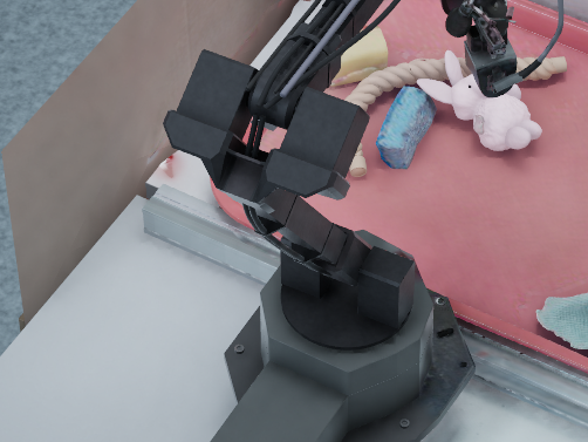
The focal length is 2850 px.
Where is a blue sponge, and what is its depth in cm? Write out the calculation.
Pixel: (397, 124)
Opposite edges: (385, 117), (422, 137)
Size in the image = √((422 − 385)² + (137 − 117)²) = 42 px
True size ≈ 3.2 cm
Depth = focal length × true size / size in the image = 2850 × 3.2 / 42 = 217.1 cm
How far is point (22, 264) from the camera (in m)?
1.997
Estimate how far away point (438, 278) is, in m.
2.023
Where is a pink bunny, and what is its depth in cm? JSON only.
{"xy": [501, 134], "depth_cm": 208.9}
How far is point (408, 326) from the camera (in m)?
1.871
